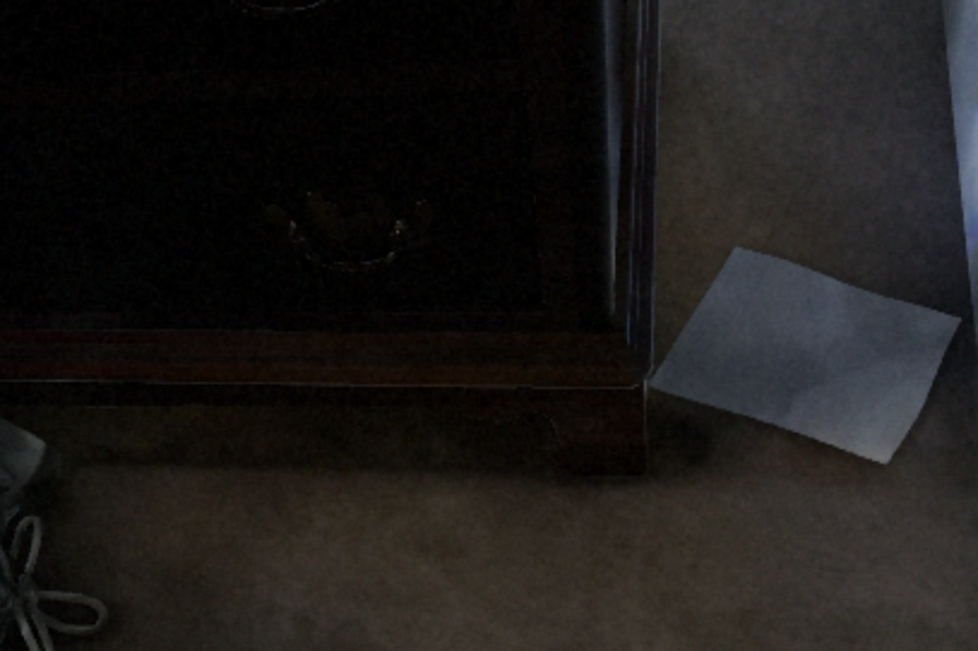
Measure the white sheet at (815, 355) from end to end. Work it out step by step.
Actual size ≈ 17.1 cm
Endpoints: (692, 314), (927, 393)
Size in pixels = √((927 - 692)² + (393 - 314)²) = 248 px
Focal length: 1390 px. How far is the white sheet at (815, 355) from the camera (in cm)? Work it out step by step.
Distance = focal length × actual size / size in pixels = 1390 × 17.1 / 248 = 95.8 cm
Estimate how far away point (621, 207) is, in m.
0.898
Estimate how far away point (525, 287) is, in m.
0.819
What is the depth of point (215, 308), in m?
0.864
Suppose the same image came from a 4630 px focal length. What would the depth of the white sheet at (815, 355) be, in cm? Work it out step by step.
Distance = focal length × actual size / size in pixels = 4630 × 17.1 / 248 = 319.2 cm
